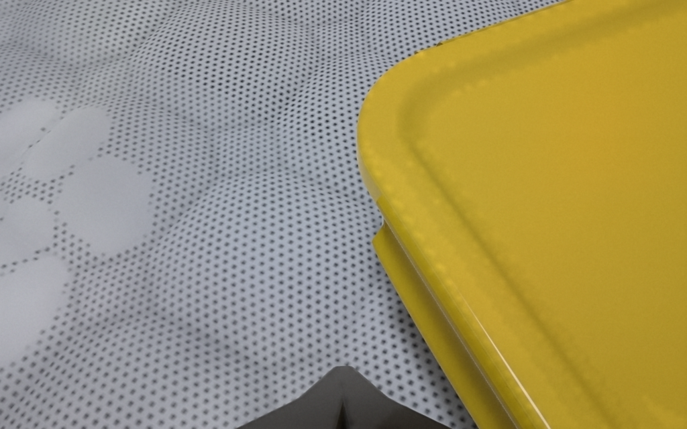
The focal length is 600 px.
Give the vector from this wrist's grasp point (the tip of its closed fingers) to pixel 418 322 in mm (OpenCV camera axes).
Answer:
(19, -12, 20)

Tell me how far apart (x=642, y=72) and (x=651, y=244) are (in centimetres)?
5.8

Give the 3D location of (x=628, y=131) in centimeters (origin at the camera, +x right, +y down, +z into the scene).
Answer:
(7.3, -2.1, 15.3)

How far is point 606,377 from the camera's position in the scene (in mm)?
116

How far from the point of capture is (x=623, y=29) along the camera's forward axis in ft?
0.576

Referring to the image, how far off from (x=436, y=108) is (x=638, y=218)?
0.184 feet

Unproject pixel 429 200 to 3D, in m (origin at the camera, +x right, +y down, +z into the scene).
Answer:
(0.020, -0.003, 0.138)

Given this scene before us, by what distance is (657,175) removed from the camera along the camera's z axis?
144 millimetres

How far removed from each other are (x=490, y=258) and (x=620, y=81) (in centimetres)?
7.2

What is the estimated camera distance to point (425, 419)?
3.06 inches

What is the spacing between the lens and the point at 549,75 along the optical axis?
16.5 cm

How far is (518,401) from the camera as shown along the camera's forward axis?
0.113 metres

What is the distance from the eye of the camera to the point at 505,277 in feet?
0.417

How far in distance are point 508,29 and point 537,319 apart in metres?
0.091

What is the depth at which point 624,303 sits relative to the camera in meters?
0.125

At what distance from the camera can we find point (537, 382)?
4.45 inches

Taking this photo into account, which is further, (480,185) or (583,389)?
(480,185)

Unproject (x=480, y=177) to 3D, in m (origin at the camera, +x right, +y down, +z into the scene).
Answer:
(0.033, -0.009, 0.144)

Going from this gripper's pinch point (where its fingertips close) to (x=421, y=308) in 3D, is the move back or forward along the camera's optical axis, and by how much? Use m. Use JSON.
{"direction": "forward", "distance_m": 0.019}

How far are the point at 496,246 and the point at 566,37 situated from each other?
0.251 ft

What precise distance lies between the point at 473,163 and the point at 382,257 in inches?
1.32

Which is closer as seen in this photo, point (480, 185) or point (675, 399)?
point (675, 399)

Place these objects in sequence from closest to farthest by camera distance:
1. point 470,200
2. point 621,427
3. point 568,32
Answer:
point 621,427 < point 470,200 < point 568,32

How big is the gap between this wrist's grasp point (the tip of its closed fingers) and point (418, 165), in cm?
5.6

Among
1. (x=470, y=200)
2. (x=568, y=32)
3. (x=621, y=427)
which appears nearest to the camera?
(x=621, y=427)

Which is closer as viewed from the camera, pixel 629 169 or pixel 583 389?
pixel 583 389
